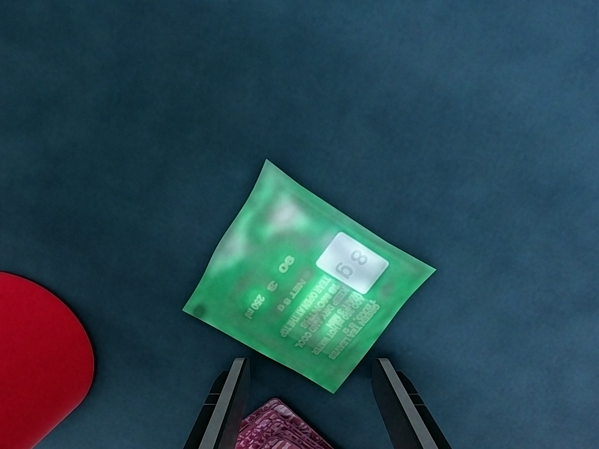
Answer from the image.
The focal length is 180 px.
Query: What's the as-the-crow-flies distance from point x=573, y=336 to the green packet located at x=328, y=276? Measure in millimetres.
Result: 146 mm
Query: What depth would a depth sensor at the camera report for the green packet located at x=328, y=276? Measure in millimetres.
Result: 86 mm
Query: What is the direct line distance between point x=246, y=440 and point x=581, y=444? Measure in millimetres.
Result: 209 mm
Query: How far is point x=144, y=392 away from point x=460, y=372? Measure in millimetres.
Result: 189 mm
